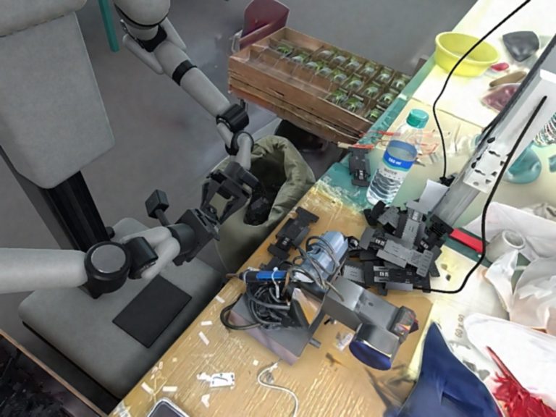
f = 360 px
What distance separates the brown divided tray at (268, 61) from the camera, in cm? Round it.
Around 148 cm.
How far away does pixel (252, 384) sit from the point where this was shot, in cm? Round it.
The depth is 52 cm.
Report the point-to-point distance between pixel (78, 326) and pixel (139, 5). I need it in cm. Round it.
93 cm or so.
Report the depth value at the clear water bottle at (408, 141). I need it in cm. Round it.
That's 64 cm.
